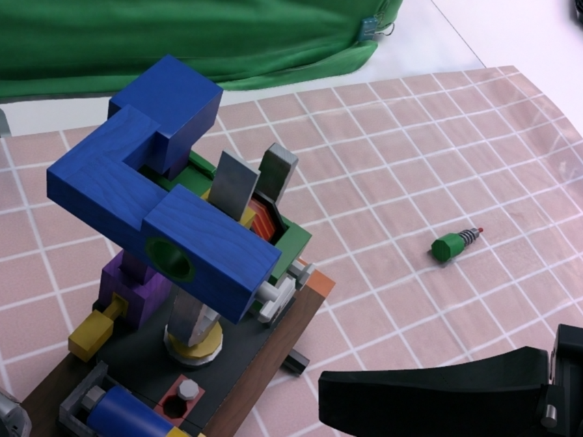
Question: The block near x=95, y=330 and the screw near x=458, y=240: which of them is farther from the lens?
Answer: the screw

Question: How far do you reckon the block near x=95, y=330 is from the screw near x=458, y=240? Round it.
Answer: 35 centimeters

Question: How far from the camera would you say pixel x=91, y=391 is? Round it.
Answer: 34 centimeters

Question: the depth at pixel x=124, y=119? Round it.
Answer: 24 centimeters

